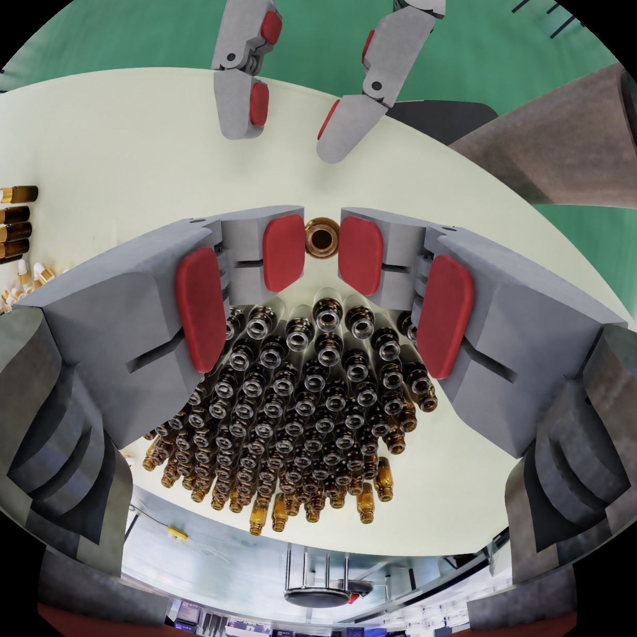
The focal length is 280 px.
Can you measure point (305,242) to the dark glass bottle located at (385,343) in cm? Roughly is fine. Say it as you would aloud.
Ten centimetres.
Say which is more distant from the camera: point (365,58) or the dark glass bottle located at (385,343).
The dark glass bottle located at (385,343).
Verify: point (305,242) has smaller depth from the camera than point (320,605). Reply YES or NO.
YES.
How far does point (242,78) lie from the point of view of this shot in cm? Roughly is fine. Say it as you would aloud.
Twelve centimetres.
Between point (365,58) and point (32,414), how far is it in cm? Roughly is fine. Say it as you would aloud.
Nineteen centimetres.
